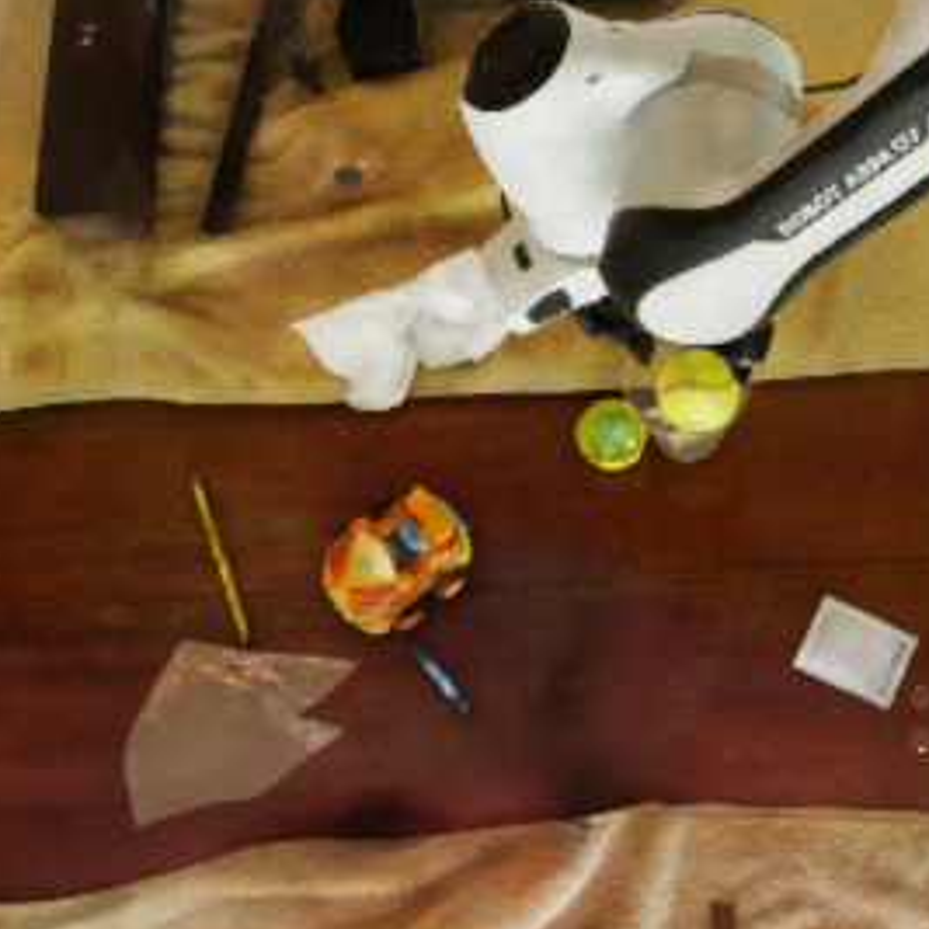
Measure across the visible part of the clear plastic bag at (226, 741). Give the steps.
Actual span ~ 14.6 cm
Edge pixels: (132, 729), (312, 752)
Span in the image = sqrt((312 - 132)**2 + (752 - 729)**2) = 181 px
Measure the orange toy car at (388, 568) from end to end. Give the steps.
Actual span ~ 12.5 cm
Edge pixels: (337, 608), (459, 515)
Span in the image = sqrt((459 - 337)**2 + (608 - 515)**2) = 153 px
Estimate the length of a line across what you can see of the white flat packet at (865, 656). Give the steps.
Actual span ~ 8.1 cm
Edge pixels: (808, 630), (904, 674)
Span in the image = sqrt((904 - 808)**2 + (674 - 630)**2) = 106 px
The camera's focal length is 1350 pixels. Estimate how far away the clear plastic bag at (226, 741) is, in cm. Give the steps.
Depth = focal length * actual span / span in the image = 1350 * 14.6 / 181 = 108.9 cm
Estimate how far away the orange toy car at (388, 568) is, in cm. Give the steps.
Depth = focal length * actual span / span in the image = 1350 * 12.5 / 153 = 110.3 cm
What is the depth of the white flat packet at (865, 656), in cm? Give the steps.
Depth = focal length * actual span / span in the image = 1350 * 8.1 / 106 = 103.2 cm
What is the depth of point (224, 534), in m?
1.169
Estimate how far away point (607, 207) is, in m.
0.771
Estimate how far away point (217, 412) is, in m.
1.206
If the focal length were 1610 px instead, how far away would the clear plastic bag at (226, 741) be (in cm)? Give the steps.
Depth = focal length * actual span / span in the image = 1610 * 14.6 / 181 = 129.9 cm
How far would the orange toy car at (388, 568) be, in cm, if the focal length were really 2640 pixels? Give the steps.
Depth = focal length * actual span / span in the image = 2640 * 12.5 / 153 = 215.7 cm
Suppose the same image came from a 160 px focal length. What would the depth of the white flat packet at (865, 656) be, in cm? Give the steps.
Depth = focal length * actual span / span in the image = 160 * 8.1 / 106 = 12.2 cm
